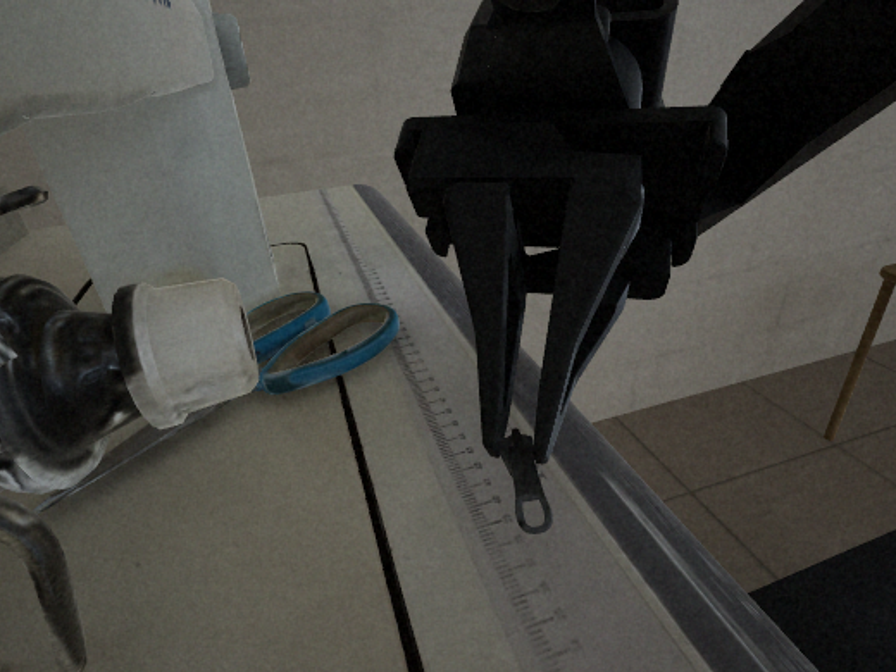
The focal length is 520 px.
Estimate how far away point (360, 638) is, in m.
0.157
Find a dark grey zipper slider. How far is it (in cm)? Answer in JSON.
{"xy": [524, 478], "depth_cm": 14.6}
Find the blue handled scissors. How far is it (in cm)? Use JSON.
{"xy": [292, 348], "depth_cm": 29.0}
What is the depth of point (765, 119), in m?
0.397
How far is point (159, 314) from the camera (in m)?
0.061
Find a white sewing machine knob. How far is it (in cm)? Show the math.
Pixel: (190, 373)
Opposite edges: (119, 363), (249, 330)
Size in the image = sqrt((249 - 119)^2 + (363 - 330)^2) = 134 px
True size: about 1.7 cm
Distance from the camera = focal length * true size / size in the image = 520 * 1.7 / 134 = 6.6 cm
